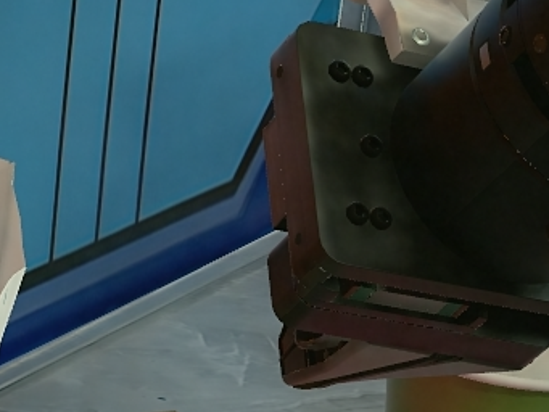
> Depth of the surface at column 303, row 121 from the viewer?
62.0 cm
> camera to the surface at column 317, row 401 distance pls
110.9 cm
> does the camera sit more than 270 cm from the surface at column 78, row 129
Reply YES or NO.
NO
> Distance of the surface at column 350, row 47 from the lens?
63.7 cm
